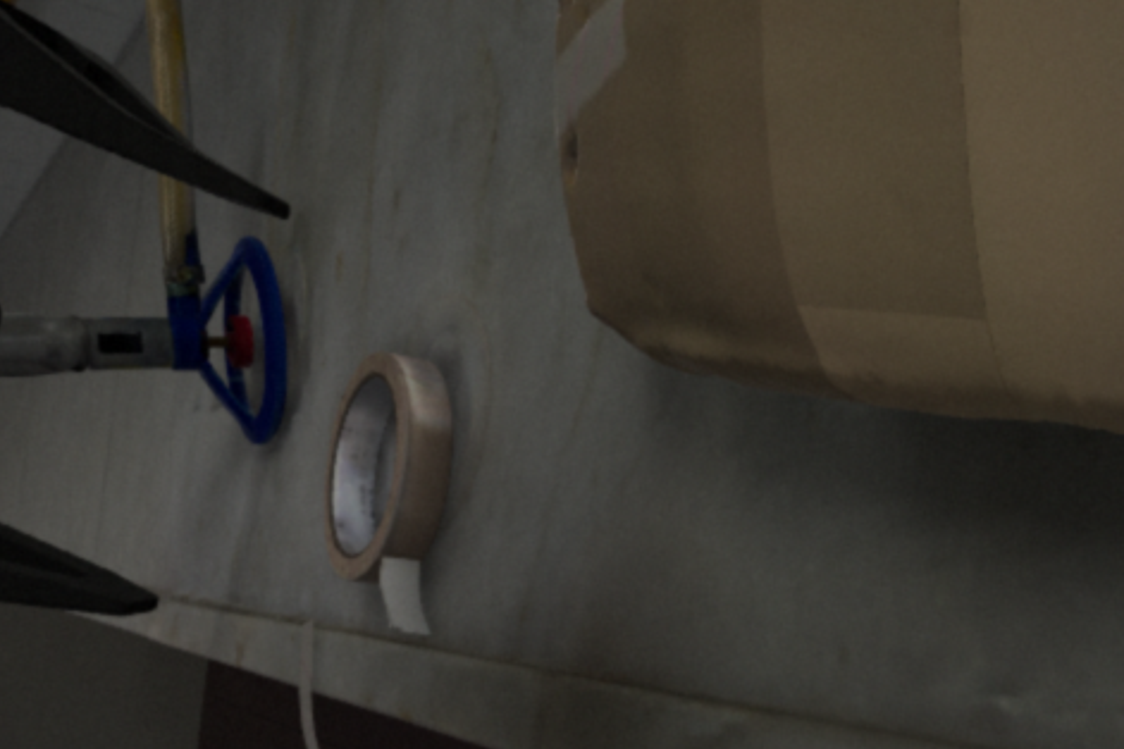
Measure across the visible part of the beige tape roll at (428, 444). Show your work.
Real span ≈ 9.4 cm
Edge pixels: (374, 583), (402, 355)
Span in pixels = √((402 − 374)² + (583 − 355)²) = 230 px
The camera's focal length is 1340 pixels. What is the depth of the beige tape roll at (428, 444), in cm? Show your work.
Depth = focal length × real span ÷ span in pixels = 1340 × 9.4 ÷ 230 = 54.8 cm
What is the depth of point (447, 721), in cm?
49.7
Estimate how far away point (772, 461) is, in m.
0.355
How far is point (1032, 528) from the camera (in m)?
0.277
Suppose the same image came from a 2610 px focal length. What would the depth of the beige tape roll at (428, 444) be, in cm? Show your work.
Depth = focal length × real span ÷ span in pixels = 2610 × 9.4 ÷ 230 = 106.7 cm
